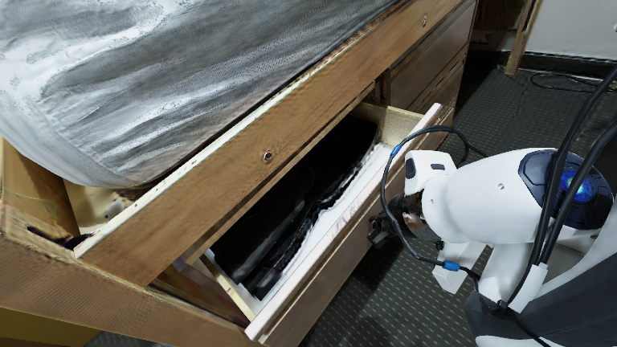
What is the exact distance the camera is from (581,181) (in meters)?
0.177

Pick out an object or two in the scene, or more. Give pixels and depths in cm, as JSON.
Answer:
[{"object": "dark gray clothing", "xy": [267, 221], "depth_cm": 57.3}]

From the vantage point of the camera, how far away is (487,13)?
1.565 meters

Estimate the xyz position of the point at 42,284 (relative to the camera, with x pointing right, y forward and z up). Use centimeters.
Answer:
(-27.6, 26.4, -11.6)

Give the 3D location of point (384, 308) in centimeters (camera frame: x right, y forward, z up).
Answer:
(30.0, 100.1, -53.4)

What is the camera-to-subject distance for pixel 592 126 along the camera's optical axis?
1.289 metres

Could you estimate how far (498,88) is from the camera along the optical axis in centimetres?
162.7

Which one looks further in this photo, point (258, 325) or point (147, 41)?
point (258, 325)

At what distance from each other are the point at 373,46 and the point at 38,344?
1810 mm

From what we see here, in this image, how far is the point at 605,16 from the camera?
131.3 cm

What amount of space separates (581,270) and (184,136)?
0.384m

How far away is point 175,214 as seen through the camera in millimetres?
346

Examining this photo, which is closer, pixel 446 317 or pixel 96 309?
pixel 96 309

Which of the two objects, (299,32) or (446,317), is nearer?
(299,32)

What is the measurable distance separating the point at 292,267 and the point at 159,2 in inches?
21.76

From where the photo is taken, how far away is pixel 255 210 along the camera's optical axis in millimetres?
651

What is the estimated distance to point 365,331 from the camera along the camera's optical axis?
0.968m

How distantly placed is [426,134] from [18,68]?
0.654m
